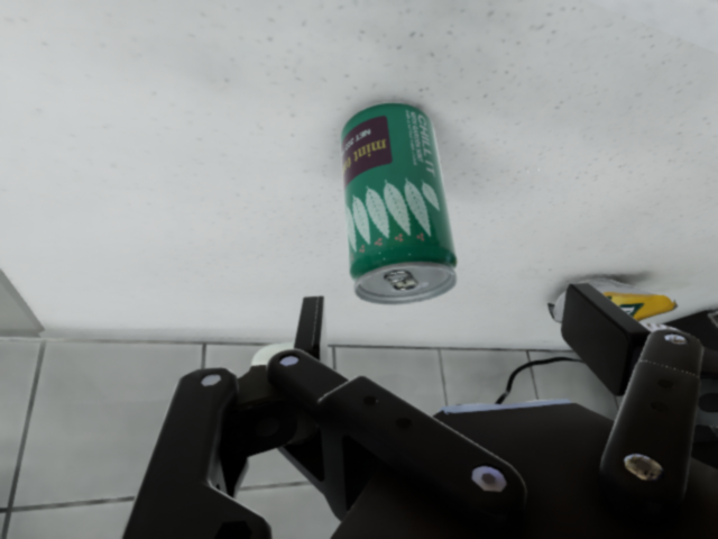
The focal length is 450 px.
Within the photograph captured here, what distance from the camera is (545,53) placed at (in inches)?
9.25

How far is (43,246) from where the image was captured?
379mm

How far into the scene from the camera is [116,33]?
20.6cm

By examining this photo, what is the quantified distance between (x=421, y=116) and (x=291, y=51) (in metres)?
0.08

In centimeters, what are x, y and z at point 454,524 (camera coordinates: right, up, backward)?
(1.5, -4.1, -7.3)

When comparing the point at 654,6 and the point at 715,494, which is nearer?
the point at 715,494

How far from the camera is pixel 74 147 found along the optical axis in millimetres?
273

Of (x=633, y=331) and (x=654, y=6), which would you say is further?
(x=654, y=6)

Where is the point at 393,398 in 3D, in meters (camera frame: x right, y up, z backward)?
(0.007, -0.026, -0.093)

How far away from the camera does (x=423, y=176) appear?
0.772 feet

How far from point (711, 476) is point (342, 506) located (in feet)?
0.23

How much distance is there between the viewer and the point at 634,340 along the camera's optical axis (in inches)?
4.89

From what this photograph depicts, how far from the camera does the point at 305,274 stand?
475mm

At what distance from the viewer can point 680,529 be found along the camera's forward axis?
0.232 ft

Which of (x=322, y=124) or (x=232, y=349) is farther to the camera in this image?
(x=232, y=349)

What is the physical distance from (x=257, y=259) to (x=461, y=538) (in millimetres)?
384

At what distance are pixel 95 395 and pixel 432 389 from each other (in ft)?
1.67
